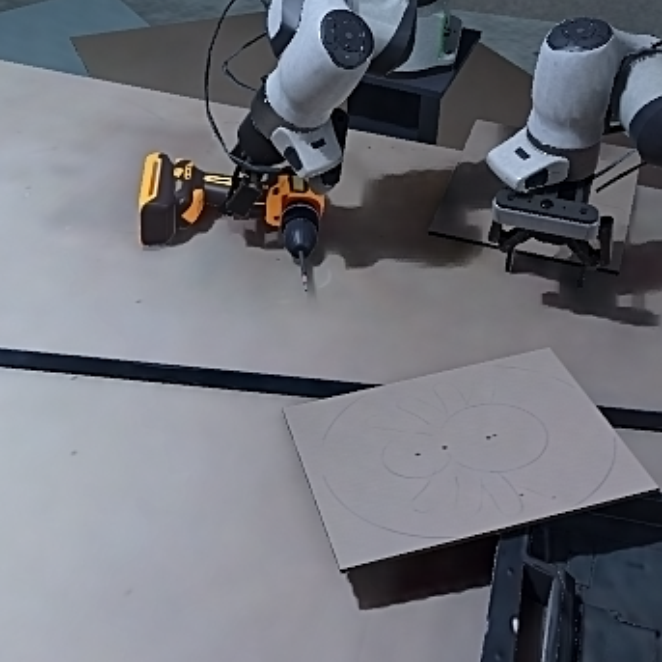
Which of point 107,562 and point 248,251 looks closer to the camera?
point 107,562

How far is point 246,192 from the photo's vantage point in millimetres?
1415

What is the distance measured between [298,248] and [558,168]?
34.8 centimetres

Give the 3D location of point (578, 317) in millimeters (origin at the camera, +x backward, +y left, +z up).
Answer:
(-1408, -304, 18)

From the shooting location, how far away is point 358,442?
1213 millimetres

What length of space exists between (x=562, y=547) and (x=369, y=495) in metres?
0.194

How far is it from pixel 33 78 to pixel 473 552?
1.104 meters

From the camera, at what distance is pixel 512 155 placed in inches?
51.44

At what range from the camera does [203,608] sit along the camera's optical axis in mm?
1092

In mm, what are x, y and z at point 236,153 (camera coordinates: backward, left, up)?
(-1536, 129, 243)

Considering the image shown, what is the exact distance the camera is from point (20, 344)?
1.348 meters

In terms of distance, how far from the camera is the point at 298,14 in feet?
4.186

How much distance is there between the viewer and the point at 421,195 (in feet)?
5.220

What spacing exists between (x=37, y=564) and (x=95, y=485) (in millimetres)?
105

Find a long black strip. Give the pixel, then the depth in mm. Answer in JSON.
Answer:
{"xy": [118, 367], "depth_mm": 1316}

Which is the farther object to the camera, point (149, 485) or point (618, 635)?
point (149, 485)

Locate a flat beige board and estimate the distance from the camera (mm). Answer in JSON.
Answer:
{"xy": [522, 458], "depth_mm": 1169}

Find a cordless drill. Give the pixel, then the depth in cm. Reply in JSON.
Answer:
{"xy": [172, 205], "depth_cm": 145.8}

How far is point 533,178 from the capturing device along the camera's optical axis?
1291mm

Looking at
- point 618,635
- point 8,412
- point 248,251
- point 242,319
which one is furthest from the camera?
point 248,251
